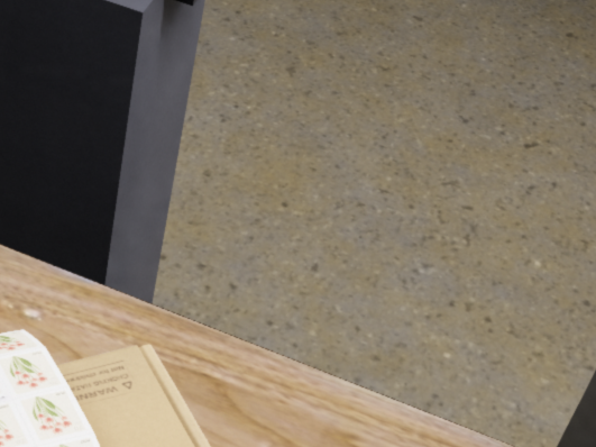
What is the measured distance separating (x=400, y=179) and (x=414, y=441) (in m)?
1.543

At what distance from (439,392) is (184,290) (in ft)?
1.212

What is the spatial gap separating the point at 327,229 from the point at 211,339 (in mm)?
1394

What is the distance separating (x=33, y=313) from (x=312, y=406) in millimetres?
136

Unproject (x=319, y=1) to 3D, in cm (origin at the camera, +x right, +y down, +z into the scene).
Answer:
(3.9, -40.2, 248.4)

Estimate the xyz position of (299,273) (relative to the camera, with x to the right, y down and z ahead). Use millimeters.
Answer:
(1, 71, 1956)

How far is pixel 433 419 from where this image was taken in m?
0.636

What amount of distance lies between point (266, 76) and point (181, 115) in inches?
49.40

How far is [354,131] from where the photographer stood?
2221mm

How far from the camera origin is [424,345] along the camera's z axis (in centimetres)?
190.1

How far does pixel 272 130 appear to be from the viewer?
218.3 centimetres

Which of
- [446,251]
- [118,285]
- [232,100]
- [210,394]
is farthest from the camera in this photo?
[232,100]

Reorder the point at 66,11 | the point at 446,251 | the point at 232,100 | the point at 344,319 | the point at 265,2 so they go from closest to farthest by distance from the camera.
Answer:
the point at 66,11
the point at 344,319
the point at 446,251
the point at 232,100
the point at 265,2

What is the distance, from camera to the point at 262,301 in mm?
1901

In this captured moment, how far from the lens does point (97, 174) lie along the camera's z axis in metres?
0.928

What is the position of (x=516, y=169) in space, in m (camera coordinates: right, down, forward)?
(0.350, -0.088, 2.230)

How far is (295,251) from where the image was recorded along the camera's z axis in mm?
1989

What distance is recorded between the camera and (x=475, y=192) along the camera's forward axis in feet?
7.105

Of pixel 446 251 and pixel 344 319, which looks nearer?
pixel 344 319

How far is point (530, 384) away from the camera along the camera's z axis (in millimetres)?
1885

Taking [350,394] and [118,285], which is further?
[118,285]

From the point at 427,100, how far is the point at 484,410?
0.665 metres

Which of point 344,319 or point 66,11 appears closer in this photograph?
point 66,11
